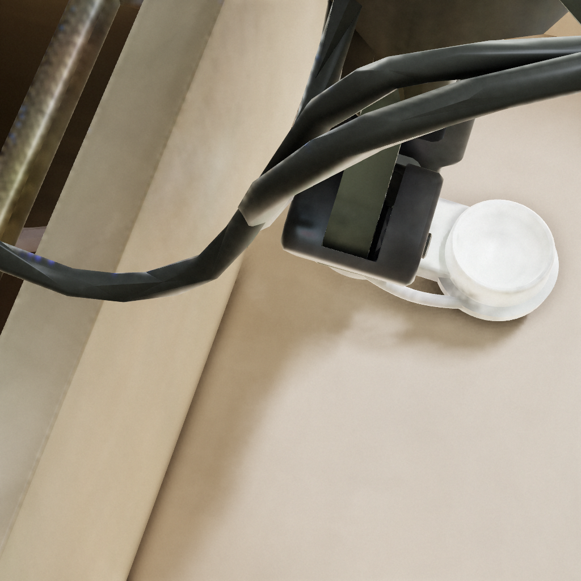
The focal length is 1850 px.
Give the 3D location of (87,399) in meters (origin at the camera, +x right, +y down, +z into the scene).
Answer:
(-0.042, 0.022, 0.379)

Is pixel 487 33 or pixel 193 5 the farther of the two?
pixel 193 5

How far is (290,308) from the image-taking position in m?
0.483

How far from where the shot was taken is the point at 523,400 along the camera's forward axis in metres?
0.467

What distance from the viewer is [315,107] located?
0.233m

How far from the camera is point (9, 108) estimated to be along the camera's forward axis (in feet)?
4.485

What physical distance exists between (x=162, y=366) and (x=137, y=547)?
0.160 feet

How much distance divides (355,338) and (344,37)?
181mm

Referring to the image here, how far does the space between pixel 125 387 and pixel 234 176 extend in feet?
0.252

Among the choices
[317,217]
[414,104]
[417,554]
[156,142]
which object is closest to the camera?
[414,104]

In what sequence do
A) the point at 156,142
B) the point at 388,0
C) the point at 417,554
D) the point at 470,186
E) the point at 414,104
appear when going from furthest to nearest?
the point at 470,186
the point at 417,554
the point at 156,142
the point at 388,0
the point at 414,104

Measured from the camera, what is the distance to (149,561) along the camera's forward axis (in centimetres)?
45.0

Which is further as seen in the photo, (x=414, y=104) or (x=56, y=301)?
(x=56, y=301)

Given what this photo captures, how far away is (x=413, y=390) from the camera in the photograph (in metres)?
0.470

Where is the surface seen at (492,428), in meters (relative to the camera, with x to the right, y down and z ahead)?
(0.050, 0.034, 0.464)

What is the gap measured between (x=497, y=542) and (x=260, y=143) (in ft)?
0.389

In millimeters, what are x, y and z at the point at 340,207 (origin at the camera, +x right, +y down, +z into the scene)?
(10, -16, 356)

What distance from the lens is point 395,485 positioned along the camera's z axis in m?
0.457

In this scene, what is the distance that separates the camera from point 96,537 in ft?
1.351

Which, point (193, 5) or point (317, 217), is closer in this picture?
point (317, 217)

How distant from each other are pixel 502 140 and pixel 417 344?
0.221 feet

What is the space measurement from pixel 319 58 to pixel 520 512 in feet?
0.597

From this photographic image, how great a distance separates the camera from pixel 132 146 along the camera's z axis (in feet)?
1.284
